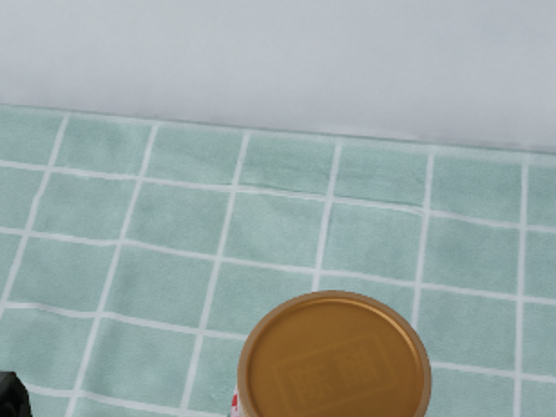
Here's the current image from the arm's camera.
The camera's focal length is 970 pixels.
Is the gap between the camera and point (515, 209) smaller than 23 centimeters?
No.
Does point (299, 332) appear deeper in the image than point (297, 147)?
No.
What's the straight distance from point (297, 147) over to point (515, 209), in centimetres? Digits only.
11.2
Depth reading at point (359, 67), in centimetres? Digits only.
46.8
